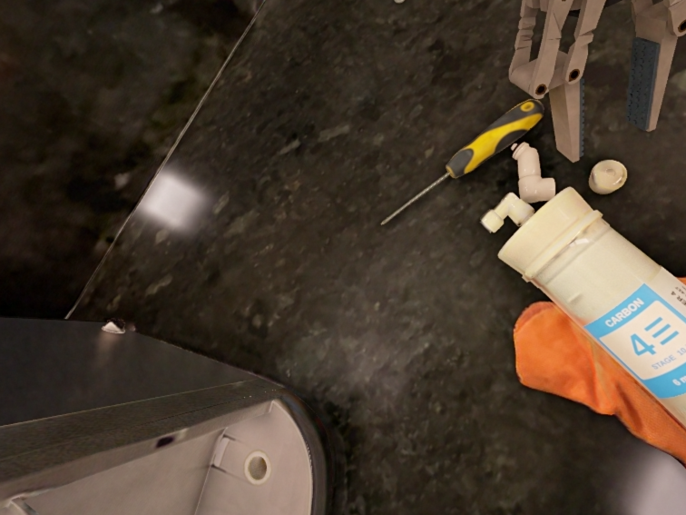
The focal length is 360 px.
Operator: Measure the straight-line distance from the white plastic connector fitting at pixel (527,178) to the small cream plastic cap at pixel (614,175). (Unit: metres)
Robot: They're about 0.056 metres apart.
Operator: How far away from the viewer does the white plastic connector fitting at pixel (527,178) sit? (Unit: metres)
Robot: About 0.252 metres.
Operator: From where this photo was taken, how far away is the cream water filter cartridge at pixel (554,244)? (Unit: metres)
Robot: It's roughly 0.198 metres from the lens.
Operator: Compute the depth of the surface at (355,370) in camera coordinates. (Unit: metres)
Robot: Around 0.282 metres.
